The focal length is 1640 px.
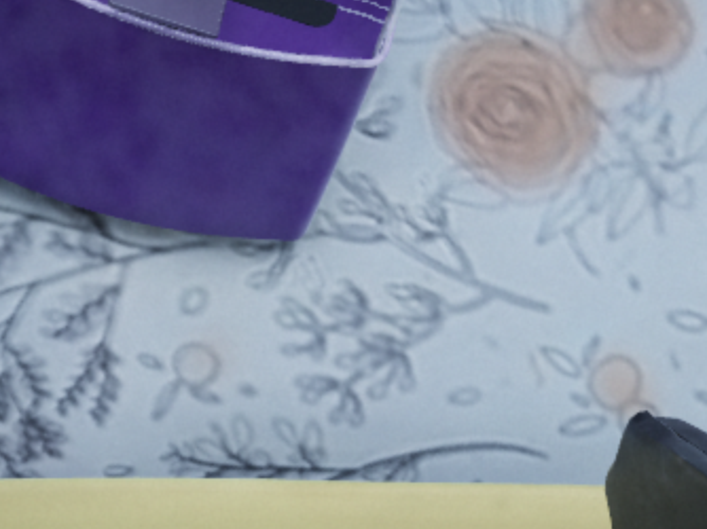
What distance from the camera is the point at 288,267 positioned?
1.155 ft

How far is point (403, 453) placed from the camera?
0.35 metres

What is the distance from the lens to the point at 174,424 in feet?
1.10

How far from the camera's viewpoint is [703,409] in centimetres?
37.3

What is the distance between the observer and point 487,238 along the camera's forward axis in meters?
0.37

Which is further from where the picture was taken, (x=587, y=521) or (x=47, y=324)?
(x=47, y=324)

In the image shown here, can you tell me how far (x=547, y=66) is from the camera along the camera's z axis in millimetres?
385

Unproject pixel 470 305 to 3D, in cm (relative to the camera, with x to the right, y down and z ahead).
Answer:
(2.5, 0.9, 36.3)

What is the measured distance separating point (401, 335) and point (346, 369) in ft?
0.05

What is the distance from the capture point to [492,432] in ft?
1.17

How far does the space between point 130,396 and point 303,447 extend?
0.04 meters

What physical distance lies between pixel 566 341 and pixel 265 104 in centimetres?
10.4

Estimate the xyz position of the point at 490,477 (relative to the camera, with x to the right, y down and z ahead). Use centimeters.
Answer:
(2.9, 4.5, 35.3)

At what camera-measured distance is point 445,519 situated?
0.25 metres

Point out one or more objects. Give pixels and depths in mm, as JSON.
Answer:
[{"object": "purple metronome", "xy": [56, 58], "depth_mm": 292}]

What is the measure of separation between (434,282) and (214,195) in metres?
0.06
